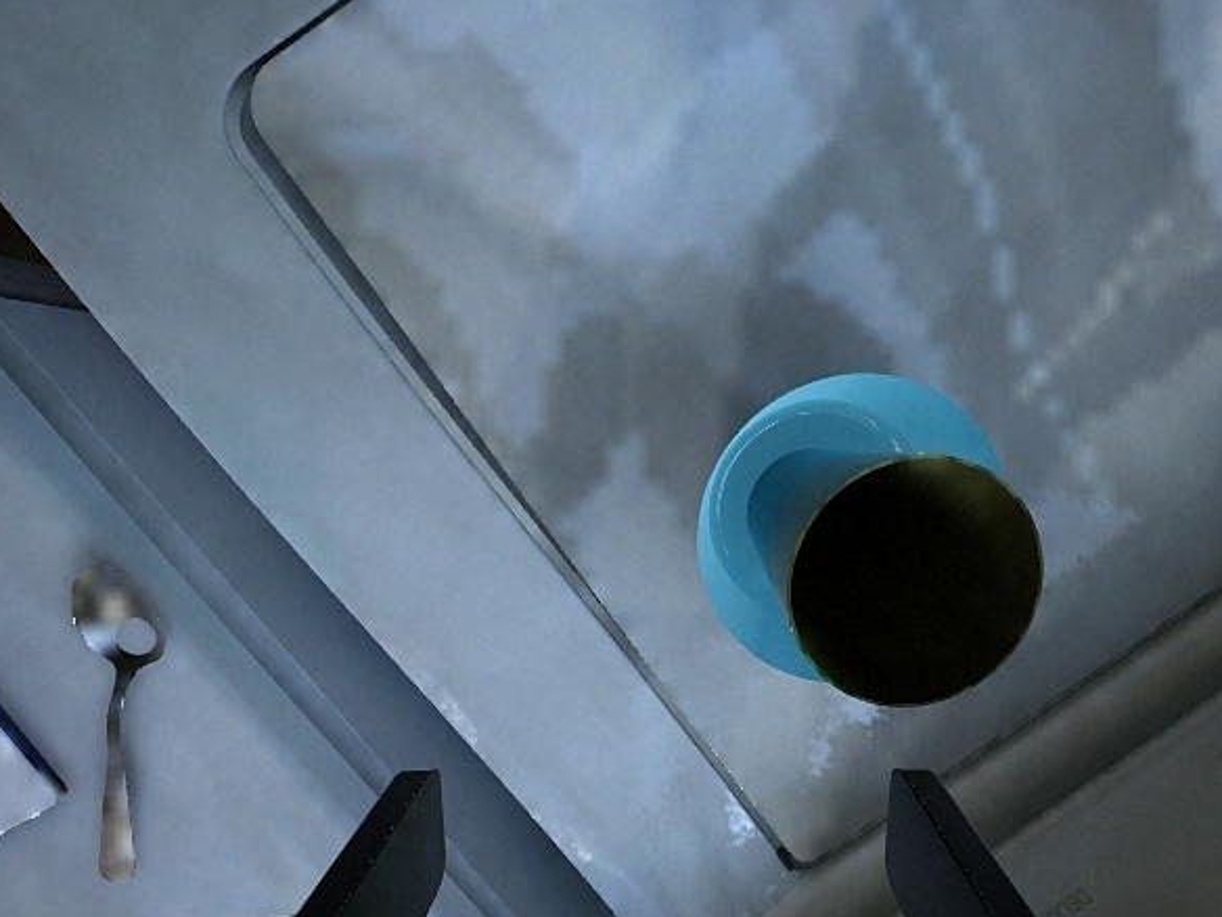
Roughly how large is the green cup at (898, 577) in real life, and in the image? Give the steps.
Physical size ≈ 7.9 cm
Edges: (768, 577), (1044, 577)
Size in pixels = 1044 − 768 = 276 px
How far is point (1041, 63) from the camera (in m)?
0.25
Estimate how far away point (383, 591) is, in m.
0.26
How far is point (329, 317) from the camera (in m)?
0.24
